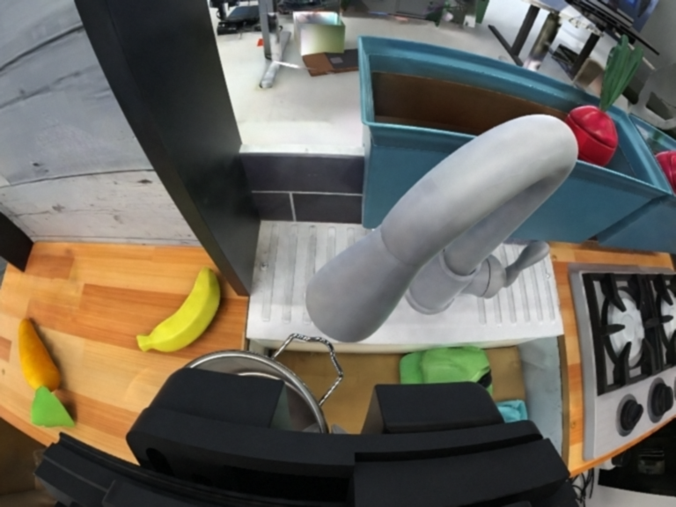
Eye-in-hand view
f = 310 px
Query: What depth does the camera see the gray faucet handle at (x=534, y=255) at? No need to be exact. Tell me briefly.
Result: Approximately 19 cm.
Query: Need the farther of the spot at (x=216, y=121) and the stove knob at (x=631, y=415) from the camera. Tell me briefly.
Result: The stove knob at (x=631, y=415) lies farther out.
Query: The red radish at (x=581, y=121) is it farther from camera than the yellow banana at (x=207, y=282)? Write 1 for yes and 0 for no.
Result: 0
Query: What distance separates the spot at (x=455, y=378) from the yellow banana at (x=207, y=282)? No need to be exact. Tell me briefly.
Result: Best guess: 25 cm.
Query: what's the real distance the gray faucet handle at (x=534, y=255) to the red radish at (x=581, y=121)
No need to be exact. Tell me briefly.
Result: 11 cm or so.
